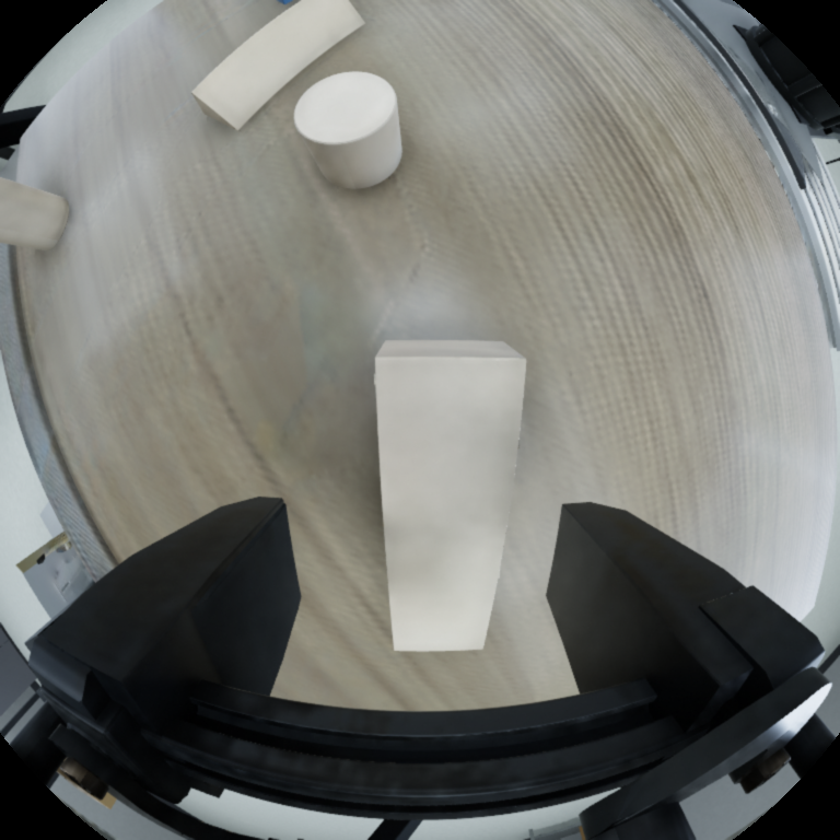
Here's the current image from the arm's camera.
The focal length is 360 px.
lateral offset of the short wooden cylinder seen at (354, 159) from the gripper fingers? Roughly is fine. 2 cm to the left or so.
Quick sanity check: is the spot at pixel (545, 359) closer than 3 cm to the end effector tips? No.
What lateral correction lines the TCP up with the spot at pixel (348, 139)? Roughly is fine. 2 cm to the left, approximately.
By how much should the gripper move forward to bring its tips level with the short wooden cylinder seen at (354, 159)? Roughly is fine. I'd say 3 cm.
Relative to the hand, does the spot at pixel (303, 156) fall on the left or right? The spot at pixel (303, 156)? left.
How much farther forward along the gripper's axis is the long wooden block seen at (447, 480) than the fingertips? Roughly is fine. 1 cm forward.
